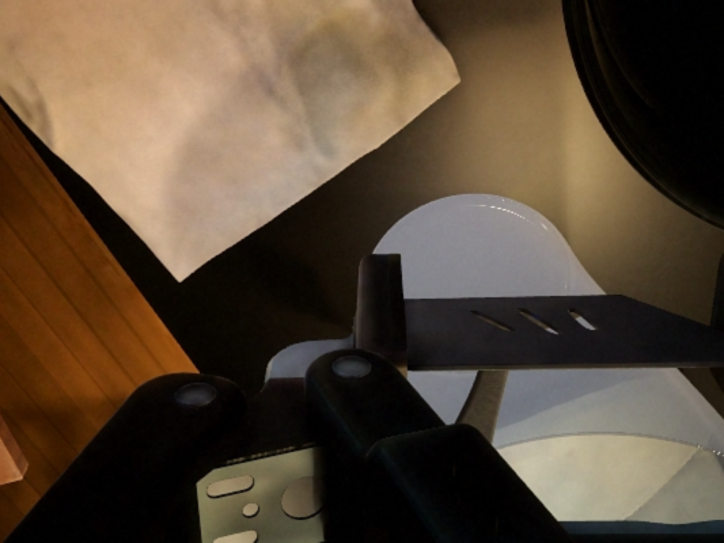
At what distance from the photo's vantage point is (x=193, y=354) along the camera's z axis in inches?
31.15

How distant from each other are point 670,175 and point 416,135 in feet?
0.975

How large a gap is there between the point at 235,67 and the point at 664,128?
29.1 cm

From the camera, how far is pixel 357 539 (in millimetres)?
129

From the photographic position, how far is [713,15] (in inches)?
24.43

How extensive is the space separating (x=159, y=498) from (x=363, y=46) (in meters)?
0.567

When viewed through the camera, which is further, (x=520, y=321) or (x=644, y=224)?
(x=644, y=224)

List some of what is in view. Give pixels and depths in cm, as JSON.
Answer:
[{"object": "slotted metal utensil", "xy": [443, 341], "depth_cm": 16.0}]

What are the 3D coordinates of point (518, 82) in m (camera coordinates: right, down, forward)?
(0.106, -0.129, 0.691)

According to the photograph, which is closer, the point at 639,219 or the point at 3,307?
the point at 639,219

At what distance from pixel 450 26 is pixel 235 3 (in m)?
0.143

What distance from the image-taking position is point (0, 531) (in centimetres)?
186.2

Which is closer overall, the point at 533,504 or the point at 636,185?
the point at 533,504

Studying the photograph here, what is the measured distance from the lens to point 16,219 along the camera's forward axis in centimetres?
156.3

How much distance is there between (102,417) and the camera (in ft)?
5.720

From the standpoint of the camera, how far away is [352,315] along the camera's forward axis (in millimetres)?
776

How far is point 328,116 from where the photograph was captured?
0.668m

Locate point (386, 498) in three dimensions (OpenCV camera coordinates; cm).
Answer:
(0.2, 2.2, 9.9)
